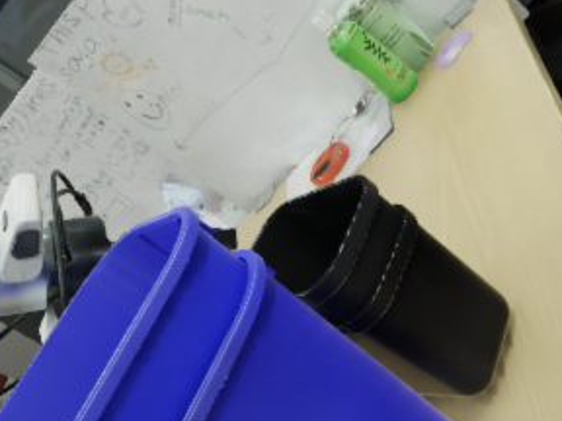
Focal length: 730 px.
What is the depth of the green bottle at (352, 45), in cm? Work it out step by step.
True span ≈ 21.0 cm
Endpoints: (316, 15), (411, 93)
Span in the image = √((411 − 316)² + (93 − 15)²) = 123 px
Distance from the camera = focal length × true span ÷ span in the image = 730 × 21.0 ÷ 123 = 124.6 cm
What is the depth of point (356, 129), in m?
1.34
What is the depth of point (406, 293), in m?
0.63
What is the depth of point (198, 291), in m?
0.42
